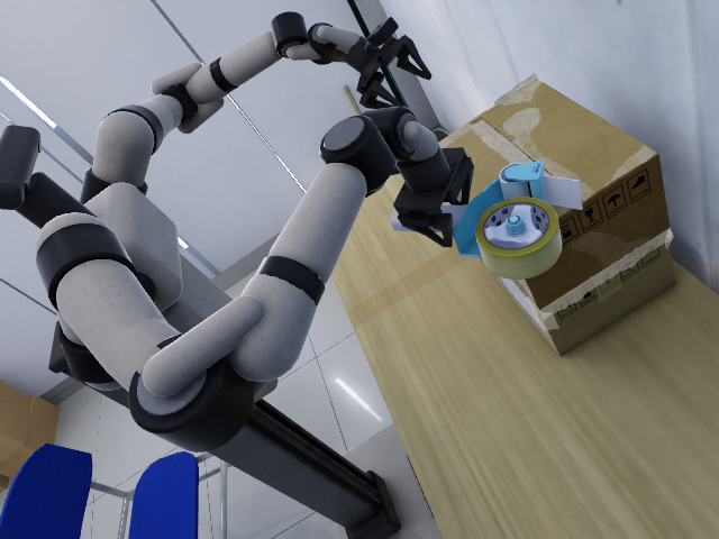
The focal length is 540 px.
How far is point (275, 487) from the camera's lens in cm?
121.4

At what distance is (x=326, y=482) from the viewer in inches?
49.74

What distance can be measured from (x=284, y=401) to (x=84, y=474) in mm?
778

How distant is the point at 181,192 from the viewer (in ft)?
8.091

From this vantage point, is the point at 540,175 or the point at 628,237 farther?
the point at 628,237

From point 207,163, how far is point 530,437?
1.938 meters

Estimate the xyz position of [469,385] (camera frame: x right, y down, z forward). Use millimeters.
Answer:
(208, 221, 1034)

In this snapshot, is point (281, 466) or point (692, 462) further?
point (281, 466)

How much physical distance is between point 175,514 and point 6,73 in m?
1.662

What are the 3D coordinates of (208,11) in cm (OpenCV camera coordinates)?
(-57.1, -97.5, 205.6)

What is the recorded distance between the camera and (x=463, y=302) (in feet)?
3.798

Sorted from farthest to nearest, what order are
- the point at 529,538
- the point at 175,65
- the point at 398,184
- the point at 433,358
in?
the point at 175,65
the point at 398,184
the point at 433,358
the point at 529,538

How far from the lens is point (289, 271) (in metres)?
0.474

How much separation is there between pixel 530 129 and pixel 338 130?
1.519ft

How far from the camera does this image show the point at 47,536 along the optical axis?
1482 millimetres

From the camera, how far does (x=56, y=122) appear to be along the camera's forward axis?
6.991 feet

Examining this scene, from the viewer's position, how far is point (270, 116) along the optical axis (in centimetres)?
237.5
